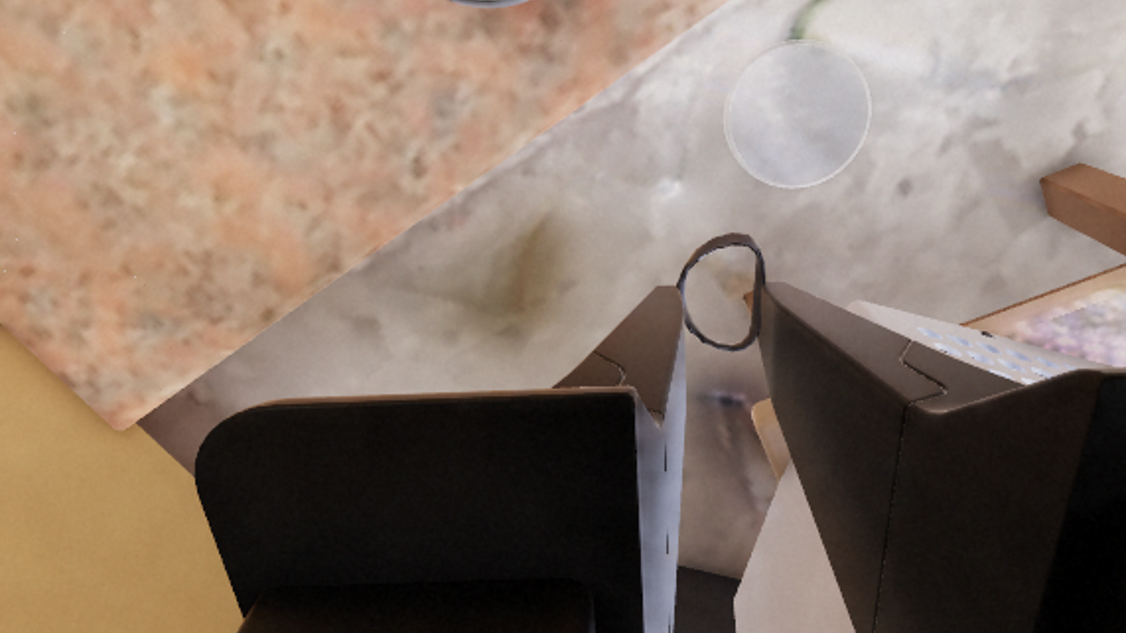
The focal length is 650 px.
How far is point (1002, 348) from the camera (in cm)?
22.0
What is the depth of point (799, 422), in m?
0.093
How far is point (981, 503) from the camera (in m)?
0.053
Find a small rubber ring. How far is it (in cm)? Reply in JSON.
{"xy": [732, 237], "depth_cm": 10.6}
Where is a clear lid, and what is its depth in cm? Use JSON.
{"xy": [807, 135], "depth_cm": 36.7}
